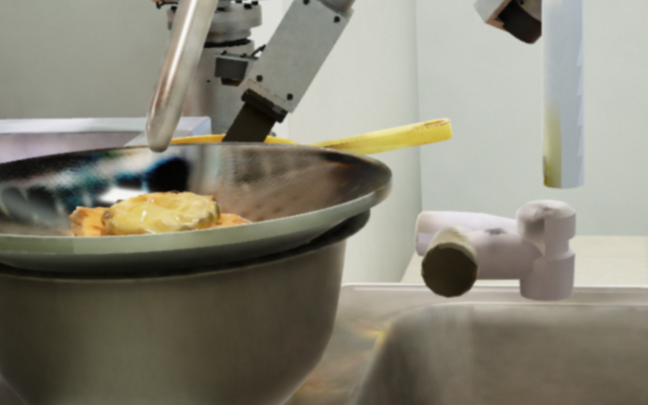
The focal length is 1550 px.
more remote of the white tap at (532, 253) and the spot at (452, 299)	the spot at (452, 299)
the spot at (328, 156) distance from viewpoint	43.6 inches
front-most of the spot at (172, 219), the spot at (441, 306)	the spot at (172, 219)
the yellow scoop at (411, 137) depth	48.3 inches
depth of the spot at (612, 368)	49.4 inches
